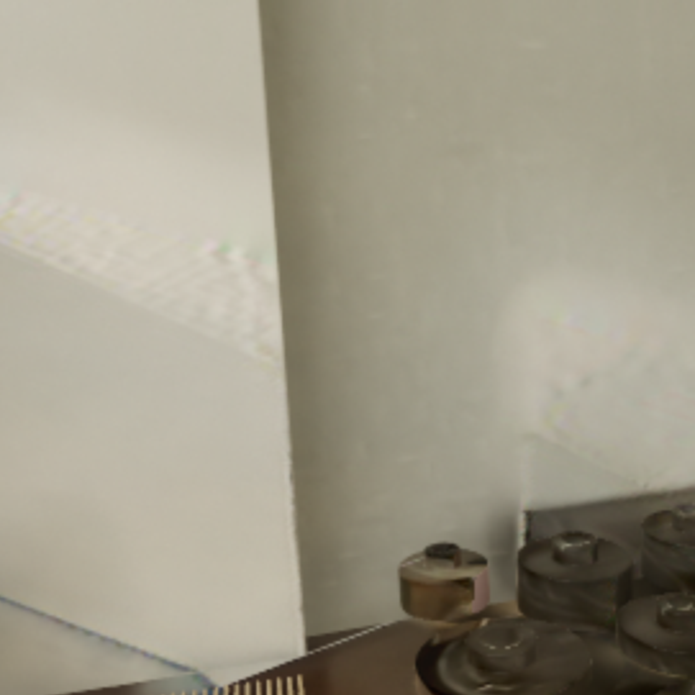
If I'm looking through this camera, how far away is pixel (509, 634)? In millimeters, please.
840 mm
From the camera, how far is pixel (437, 593)? In millimeters, please.
922 mm
Is the separation between pixel (575, 550) and the camera under 700 mm? (yes/no)
no
